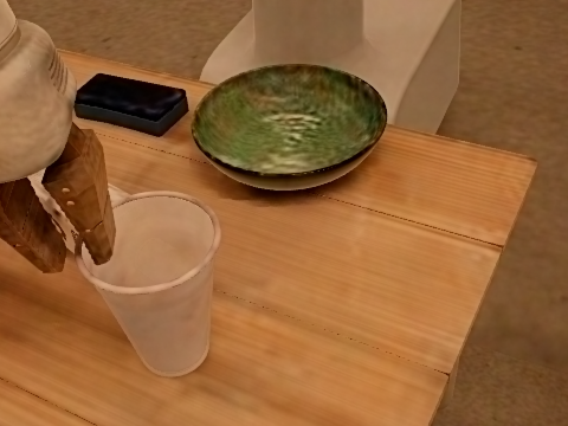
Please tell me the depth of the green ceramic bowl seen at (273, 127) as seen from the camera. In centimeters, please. I'd estimate 80.0 centimetres.
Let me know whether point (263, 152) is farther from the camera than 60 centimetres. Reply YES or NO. YES
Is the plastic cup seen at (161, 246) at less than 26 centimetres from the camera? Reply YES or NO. NO
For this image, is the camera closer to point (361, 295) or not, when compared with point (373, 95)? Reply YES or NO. YES
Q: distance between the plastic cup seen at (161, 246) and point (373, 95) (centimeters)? About 32.1 centimetres, straight-line.
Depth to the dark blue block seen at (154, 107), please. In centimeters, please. 80.5 centimetres from the camera.
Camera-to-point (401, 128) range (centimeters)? It's roughly 80.0 centimetres from the lens.
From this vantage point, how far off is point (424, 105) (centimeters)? 126.0 centimetres or so.
